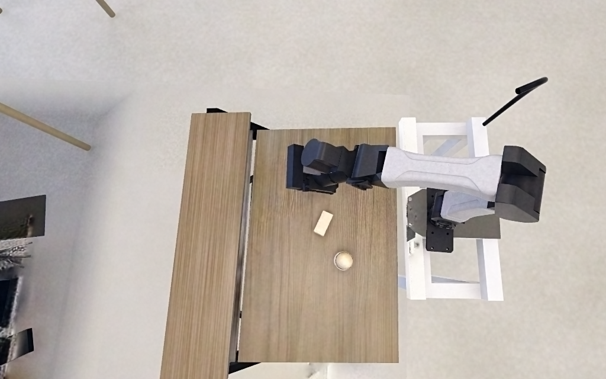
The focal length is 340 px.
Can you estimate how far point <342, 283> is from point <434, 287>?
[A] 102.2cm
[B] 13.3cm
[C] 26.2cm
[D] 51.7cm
C
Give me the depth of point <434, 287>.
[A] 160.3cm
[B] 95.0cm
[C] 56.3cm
B
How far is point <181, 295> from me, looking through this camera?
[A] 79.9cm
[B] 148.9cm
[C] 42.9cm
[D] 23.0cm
A
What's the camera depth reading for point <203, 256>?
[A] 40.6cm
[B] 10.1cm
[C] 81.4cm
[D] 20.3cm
C
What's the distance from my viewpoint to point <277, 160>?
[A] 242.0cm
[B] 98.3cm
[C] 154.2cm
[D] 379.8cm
B
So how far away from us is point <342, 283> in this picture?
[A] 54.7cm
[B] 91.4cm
B
